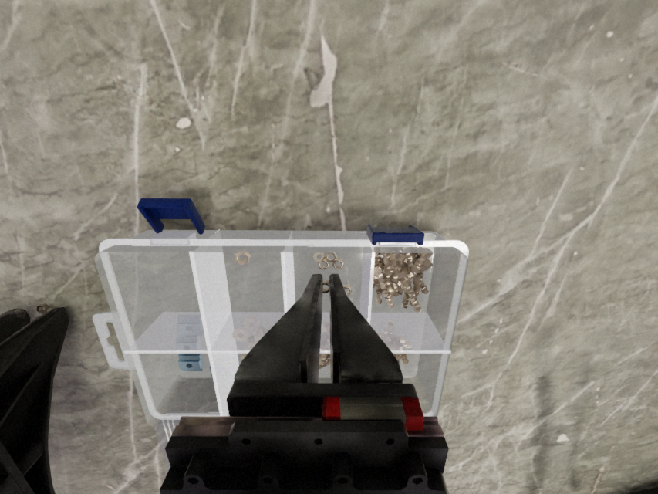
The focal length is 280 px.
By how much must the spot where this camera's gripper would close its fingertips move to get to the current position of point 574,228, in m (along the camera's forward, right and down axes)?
(0.014, 0.164, -0.041)

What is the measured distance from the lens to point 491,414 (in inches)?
9.76

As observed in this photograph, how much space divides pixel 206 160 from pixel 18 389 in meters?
0.169

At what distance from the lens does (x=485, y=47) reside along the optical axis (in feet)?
0.491

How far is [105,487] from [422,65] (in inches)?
17.88

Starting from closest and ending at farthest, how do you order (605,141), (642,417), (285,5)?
1. (285,5)
2. (605,141)
3. (642,417)

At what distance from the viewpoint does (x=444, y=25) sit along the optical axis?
0.146 meters

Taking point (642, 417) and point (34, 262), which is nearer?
point (34, 262)

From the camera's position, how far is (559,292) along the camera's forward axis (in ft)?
0.667

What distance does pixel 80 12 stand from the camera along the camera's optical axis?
0.476ft

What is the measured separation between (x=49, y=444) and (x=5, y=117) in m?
0.283

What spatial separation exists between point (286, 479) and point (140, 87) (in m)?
0.194

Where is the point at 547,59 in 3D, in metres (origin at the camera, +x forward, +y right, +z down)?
(0.151, 0.118, -0.101)

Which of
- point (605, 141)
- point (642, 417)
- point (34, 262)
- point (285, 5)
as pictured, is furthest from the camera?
point (642, 417)

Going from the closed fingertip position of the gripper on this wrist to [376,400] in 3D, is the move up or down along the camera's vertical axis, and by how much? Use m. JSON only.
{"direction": "down", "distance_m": 0.018}

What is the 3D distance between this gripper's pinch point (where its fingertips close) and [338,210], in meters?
0.054

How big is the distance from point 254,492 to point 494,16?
8.79 inches

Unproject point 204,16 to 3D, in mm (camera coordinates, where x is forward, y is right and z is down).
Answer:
(145, -64, -117)

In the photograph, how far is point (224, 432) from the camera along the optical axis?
8.4 cm

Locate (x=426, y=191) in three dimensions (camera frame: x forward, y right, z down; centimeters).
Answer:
(17.7, 6.2, -3.5)

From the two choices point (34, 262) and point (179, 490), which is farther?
point (34, 262)

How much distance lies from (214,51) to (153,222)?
9.6 cm

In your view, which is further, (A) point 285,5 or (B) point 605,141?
(B) point 605,141

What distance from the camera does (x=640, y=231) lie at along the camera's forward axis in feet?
0.612

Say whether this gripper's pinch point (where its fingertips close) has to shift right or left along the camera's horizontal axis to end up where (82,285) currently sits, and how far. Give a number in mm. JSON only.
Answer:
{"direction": "left", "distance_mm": 171}

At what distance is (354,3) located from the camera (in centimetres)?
14.3

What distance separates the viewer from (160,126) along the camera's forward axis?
6.47 inches
